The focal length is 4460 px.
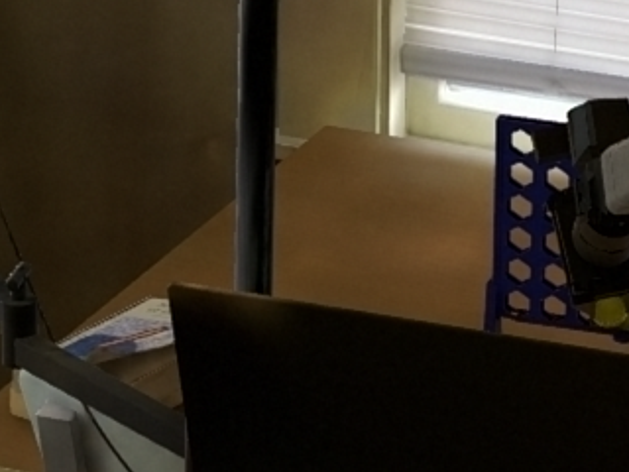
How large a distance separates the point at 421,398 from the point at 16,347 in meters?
0.44

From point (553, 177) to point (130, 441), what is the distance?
3.413 ft

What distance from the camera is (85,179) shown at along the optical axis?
4.93 metres

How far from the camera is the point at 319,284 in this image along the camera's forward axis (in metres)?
4.32

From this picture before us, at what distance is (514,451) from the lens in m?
3.01

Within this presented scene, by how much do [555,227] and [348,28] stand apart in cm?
84.5

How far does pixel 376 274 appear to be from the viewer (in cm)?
434.7

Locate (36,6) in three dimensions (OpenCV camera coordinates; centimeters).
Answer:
(-30.4, -25.0, 487.8)

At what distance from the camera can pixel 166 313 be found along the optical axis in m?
4.10

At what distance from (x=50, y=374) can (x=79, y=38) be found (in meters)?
1.59

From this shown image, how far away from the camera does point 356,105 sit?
4738mm

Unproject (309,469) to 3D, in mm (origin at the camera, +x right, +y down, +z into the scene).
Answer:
(-3, 160, 3071)

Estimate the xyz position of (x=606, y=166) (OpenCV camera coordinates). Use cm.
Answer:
(24.2, -5.8, 369.2)

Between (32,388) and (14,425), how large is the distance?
0.31m

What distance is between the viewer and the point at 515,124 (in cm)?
405.1

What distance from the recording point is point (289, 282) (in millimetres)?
4327

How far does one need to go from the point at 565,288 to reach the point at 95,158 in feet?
3.14

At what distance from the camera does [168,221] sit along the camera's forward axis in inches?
193.18
